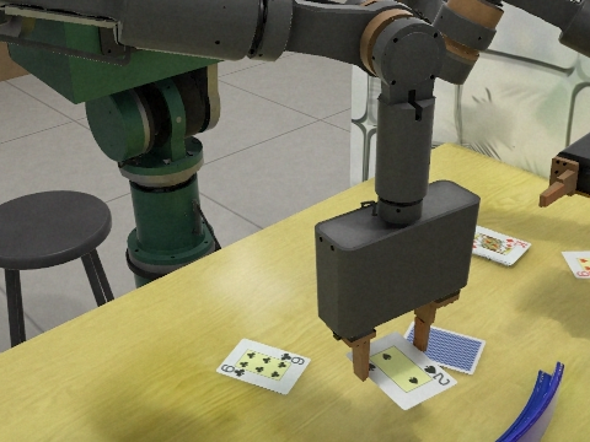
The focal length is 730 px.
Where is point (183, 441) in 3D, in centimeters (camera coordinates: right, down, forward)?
(-10.8, 21.4, 70.7)

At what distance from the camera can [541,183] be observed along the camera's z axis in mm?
1152

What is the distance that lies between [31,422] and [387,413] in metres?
0.36

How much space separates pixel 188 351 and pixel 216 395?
3.15 inches

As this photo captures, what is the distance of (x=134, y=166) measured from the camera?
1014mm

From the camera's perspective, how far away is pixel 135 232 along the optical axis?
1.15m

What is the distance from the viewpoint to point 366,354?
2.100 ft

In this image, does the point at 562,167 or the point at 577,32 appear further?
the point at 577,32

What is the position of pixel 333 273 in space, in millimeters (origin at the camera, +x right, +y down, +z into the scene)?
(30, 41, 568)

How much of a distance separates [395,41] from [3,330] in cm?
181.5

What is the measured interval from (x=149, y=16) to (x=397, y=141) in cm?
19.8

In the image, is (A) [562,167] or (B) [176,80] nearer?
(A) [562,167]

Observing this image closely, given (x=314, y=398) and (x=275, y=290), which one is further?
(x=275, y=290)

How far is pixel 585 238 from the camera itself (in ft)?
3.32

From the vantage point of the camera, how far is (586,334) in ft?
2.74

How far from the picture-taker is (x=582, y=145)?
78.5 centimetres

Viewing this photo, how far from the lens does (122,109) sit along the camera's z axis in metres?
0.94
